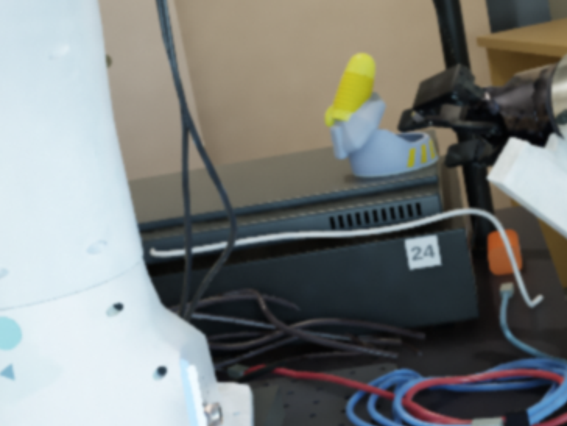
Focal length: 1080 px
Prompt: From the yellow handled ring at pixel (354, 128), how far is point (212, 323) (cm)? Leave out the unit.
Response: 22.7

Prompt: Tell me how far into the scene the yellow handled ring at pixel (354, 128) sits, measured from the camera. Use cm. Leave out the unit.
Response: 102.4

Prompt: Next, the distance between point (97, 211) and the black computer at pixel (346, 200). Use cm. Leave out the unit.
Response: 47.3

